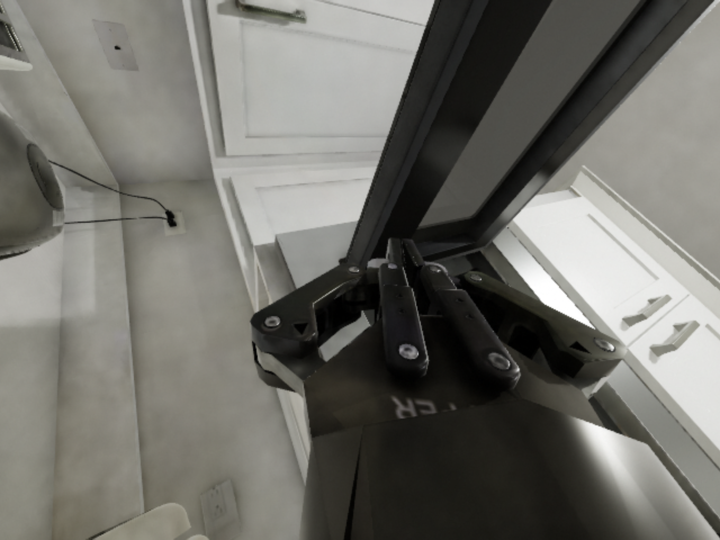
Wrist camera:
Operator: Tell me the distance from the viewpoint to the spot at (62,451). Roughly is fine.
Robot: The camera is 58 cm from the spot at (62,451).
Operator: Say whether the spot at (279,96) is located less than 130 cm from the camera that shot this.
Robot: yes
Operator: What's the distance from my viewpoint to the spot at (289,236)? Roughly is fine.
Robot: Its depth is about 39 cm.
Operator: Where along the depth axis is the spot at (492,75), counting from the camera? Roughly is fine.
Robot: 21 cm from the camera.
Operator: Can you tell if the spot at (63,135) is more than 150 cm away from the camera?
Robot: no
